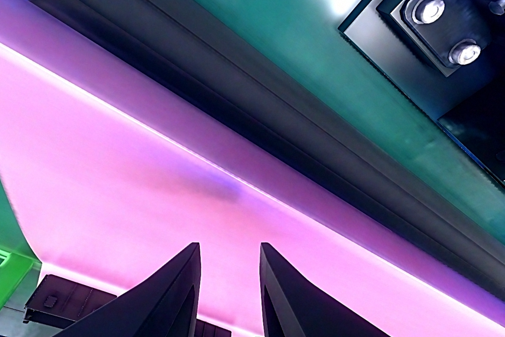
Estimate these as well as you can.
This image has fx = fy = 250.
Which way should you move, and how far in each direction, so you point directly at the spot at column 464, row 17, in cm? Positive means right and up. 12.2, 9.2
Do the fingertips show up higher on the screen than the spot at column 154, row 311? yes
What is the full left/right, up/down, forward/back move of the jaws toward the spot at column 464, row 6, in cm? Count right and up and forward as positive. 12.0, 9.6, 7.5
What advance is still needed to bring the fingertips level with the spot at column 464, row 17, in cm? 7.6
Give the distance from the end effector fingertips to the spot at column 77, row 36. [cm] 10.3
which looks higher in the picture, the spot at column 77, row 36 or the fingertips the spot at column 77, row 36
